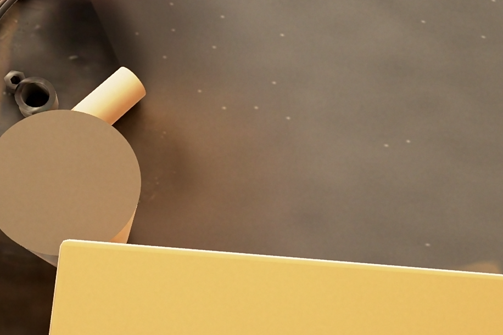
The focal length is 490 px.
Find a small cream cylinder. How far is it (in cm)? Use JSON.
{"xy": [124, 82], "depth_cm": 47.8}
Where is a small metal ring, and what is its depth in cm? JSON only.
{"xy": [48, 88], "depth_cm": 47.4}
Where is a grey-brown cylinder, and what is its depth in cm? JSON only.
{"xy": [55, 177], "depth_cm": 29.5}
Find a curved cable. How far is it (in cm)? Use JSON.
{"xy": [1, 10], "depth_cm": 49.6}
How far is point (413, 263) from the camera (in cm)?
53.8
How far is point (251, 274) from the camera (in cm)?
19.6
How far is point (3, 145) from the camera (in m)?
0.293
